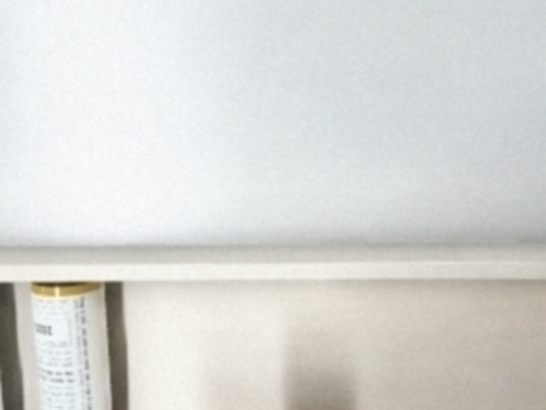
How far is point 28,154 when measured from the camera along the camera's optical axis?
0.656 feet

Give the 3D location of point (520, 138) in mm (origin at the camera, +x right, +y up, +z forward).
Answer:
(85, 22, 203)

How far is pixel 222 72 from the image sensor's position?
19.8cm

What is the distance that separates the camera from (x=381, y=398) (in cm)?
21.3

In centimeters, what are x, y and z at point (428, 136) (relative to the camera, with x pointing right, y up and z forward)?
(5.3, 2.3, 20.3)

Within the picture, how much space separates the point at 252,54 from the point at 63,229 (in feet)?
0.297

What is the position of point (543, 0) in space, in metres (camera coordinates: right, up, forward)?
(0.088, 0.066, 0.197)

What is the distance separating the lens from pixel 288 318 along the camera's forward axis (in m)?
0.208

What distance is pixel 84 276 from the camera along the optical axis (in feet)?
0.586

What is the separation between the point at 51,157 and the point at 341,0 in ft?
0.368

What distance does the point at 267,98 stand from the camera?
0.654 ft

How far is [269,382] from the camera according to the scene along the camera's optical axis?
0.212 m

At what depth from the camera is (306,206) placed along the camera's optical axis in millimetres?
205

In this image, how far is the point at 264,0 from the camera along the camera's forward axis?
195mm
